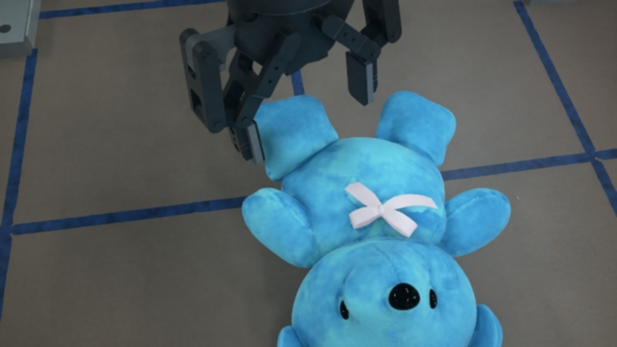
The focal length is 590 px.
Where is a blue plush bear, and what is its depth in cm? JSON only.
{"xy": [363, 297], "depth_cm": 31.8}
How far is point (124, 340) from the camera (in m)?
0.42
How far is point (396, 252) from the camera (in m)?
0.33
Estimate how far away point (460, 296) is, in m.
0.36
